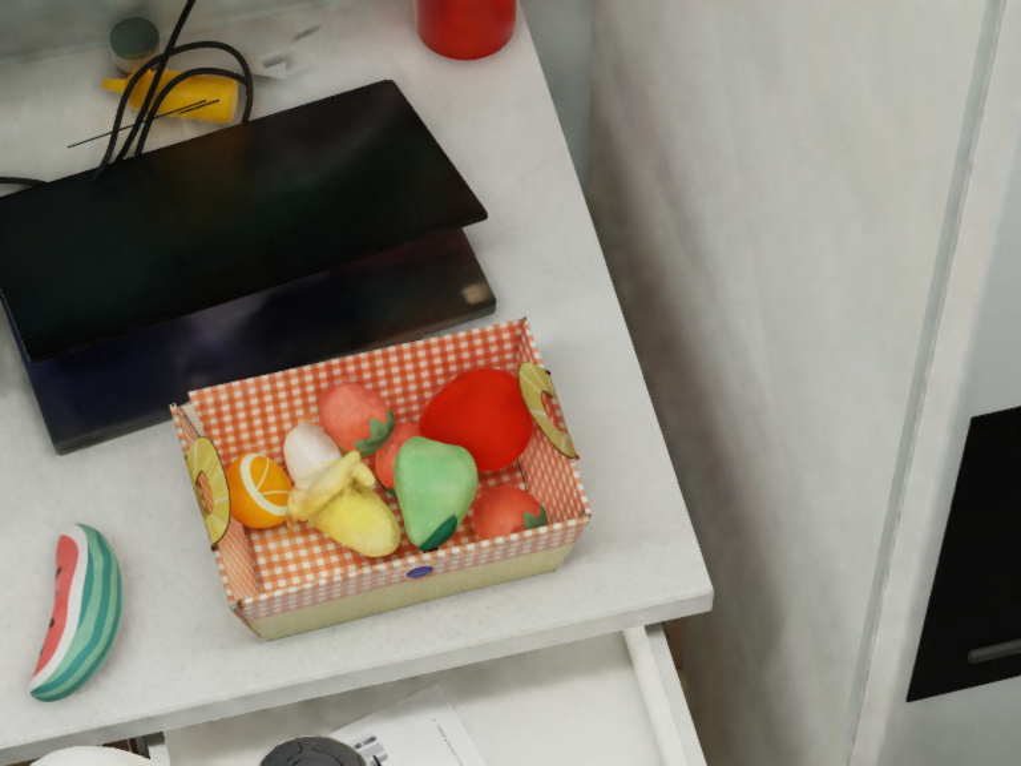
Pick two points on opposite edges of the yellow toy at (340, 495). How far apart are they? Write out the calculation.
True size ≈ 6.5 cm
Edges: (326, 534), (357, 451)
Size in pixels = √((357 - 326)² + (534 - 451)²) = 89 px
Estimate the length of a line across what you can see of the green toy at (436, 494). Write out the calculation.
True size ≈ 5.6 cm
Edges: (396, 494), (474, 494)
Size in pixels = 474 - 396 = 78 px
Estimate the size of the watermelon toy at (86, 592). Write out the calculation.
True size ≈ 12.5 cm
Edges: (67, 696), (99, 530)
Size in pixels = √((99 - 67)² + (696 - 530)²) = 169 px
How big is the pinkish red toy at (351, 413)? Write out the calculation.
True size ≈ 5.6 cm
Edges: (327, 389), (382, 444)
Size in pixels = √((382 - 327)² + (444 - 389)²) = 78 px
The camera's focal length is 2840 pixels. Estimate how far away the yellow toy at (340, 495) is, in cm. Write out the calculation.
Depth = focal length · true size / size in pixels = 2840 · 6.5 / 89 = 207.4 cm
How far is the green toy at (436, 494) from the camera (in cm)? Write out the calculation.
Depth = focal length · true size / size in pixels = 2840 · 5.6 / 78 = 203.9 cm
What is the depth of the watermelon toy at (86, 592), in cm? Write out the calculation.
Depth = focal length · true size / size in pixels = 2840 · 12.5 / 169 = 210.1 cm
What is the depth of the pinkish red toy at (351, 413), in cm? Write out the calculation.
Depth = focal length · true size / size in pixels = 2840 · 5.6 / 78 = 203.9 cm
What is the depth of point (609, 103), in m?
2.444
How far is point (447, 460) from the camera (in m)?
2.016
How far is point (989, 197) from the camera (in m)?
1.485
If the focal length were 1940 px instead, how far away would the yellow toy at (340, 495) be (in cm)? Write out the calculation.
Depth = focal length · true size / size in pixels = 1940 · 6.5 / 89 = 141.7 cm
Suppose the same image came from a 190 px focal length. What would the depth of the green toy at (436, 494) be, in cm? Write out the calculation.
Depth = focal length · true size / size in pixels = 190 · 5.6 / 78 = 13.6 cm
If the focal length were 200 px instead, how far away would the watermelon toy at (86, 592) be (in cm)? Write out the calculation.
Depth = focal length · true size / size in pixels = 200 · 12.5 / 169 = 14.8 cm
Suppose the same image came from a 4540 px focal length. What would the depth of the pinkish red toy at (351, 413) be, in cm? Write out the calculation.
Depth = focal length · true size / size in pixels = 4540 · 5.6 / 78 = 325.9 cm
